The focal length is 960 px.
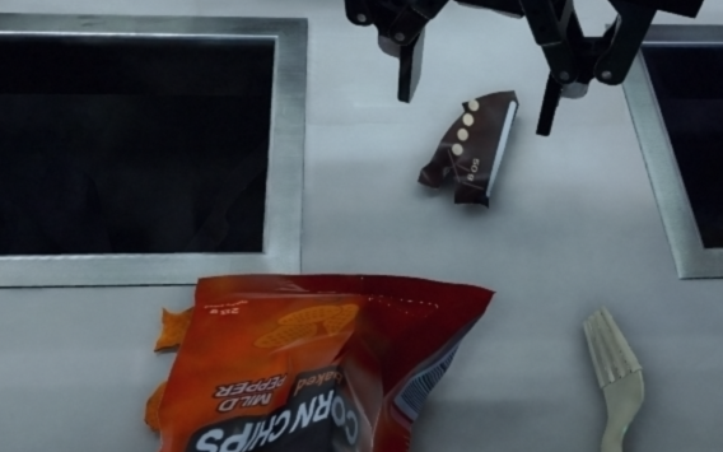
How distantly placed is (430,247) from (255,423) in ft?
0.497

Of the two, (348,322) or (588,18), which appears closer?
(348,322)

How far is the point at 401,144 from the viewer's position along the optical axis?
0.511 metres

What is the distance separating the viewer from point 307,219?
1.572ft

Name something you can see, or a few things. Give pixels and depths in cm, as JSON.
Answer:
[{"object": "white plastic fork", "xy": [625, 410], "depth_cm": 40.5}, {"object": "brown candy wrapper", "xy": [466, 147], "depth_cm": 49.2}]

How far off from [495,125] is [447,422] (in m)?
0.165

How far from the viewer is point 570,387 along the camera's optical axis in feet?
1.394

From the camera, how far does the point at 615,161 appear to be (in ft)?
1.664

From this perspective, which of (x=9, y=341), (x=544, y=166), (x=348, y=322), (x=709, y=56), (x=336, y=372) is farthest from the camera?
(x=709, y=56)

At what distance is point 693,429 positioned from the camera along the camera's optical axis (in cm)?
41.3

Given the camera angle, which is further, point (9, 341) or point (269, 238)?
point (269, 238)

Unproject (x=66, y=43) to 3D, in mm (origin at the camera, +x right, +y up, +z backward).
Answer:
(-167, 104, -559)

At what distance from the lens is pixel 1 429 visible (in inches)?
16.17

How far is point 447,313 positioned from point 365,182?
119mm

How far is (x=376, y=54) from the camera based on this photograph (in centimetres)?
55.3

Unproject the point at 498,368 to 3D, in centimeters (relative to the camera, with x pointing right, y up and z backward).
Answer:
(6.1, -6.3, -43.0)

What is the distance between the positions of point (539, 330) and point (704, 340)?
0.078 meters

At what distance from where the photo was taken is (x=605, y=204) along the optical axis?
489mm
